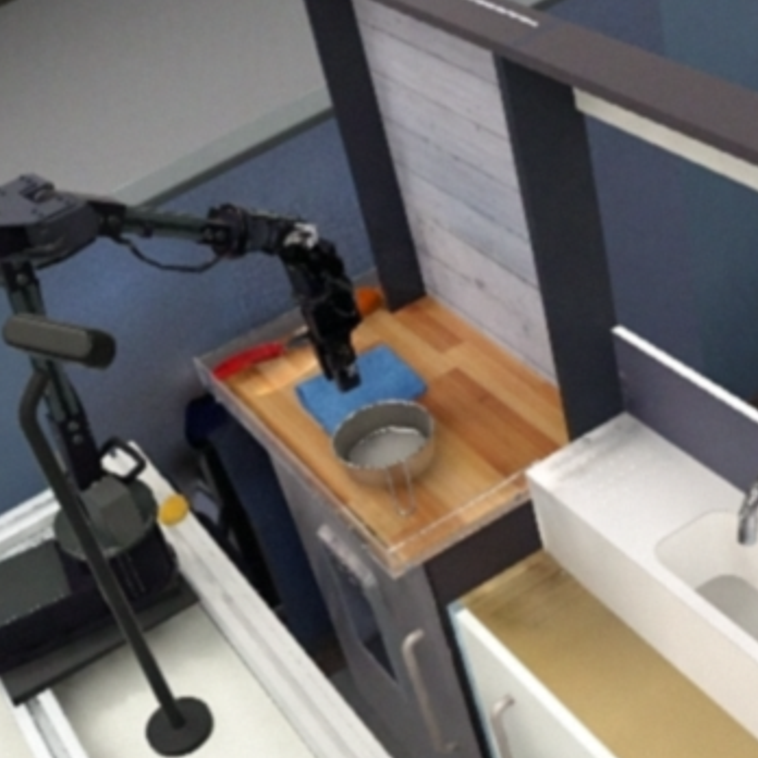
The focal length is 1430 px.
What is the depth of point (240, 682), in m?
1.261
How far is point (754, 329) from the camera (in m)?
1.976
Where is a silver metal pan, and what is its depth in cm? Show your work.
Pixel: (377, 430)
Opposite edges: (333, 434), (428, 466)
Size in the image = √((428 − 333)² + (466 − 434)²) = 100 px
Actual size ≈ 10.1 cm
Distance from the camera = focal length × actual size / size in the image = 1430 × 10.1 / 100 = 144.4 cm
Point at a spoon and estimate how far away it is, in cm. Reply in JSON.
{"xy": [240, 362], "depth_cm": 154.7}
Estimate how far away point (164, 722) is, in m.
1.238
